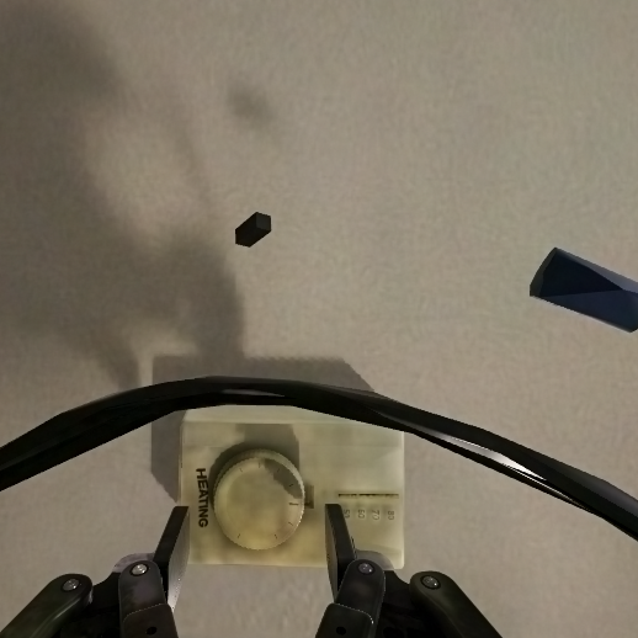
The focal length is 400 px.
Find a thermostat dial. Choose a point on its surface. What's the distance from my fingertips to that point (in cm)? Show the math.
Where the fingertips would meet: at (258, 522), depth ≈ 17.4 cm
Thermostat dial: at (269, 478), depth ≈ 18.9 cm
Forward = object depth - fingertip depth = 18.9 - 17.4 = 1.5 cm
Right of the fingertips ≈ 0.5 cm
Down from the fingertips ≈ -1.1 cm
Straight-line distance = sqrt(forward^2 + right^2 + down^2) = sqrt(1.5^2 + 0.5^2 + (-1.1)^2) = 1.9 cm
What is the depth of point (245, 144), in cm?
24.5
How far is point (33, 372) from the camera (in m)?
0.24
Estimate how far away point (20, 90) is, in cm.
24.8
